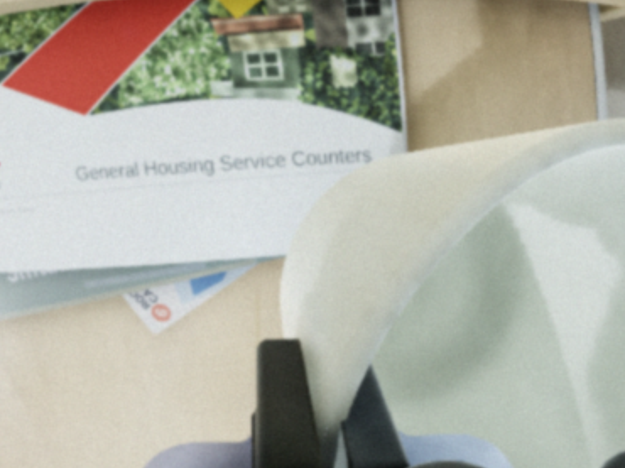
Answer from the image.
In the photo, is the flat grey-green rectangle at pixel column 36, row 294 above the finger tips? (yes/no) Yes.
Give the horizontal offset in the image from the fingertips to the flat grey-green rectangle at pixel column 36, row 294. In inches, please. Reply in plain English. Probably 4 inches left.
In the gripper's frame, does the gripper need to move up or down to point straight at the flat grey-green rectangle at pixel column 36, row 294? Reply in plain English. The gripper should go down.
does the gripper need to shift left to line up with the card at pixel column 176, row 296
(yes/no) Yes.
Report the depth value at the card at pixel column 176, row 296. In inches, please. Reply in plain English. I'd say 9 inches.
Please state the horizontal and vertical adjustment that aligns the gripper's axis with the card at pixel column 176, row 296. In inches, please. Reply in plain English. Move the gripper 2 inches left and 1 inch down.
